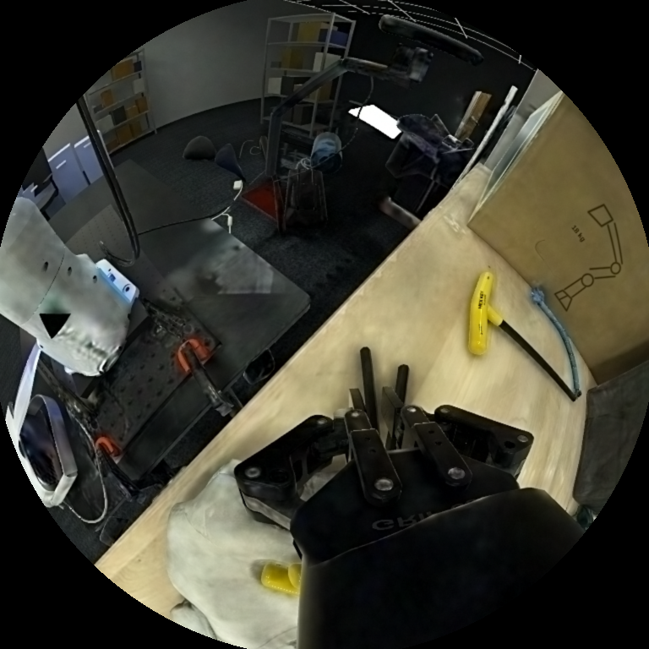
What distance is the blue cord near x=537, y=298 from the camera at? approximately 10.7 inches
What distance is the yellow wrench near x=482, y=315 from the camera at? approximately 8.5 inches
What distance is the surface at x=276, y=203 from the camera at? approximately 56.9 inches
What distance is the surface at x=279, y=256 from the camera at? approximately 52.3 inches
What distance is the surface at x=269, y=572 from the camera at? approximately 3.2 inches
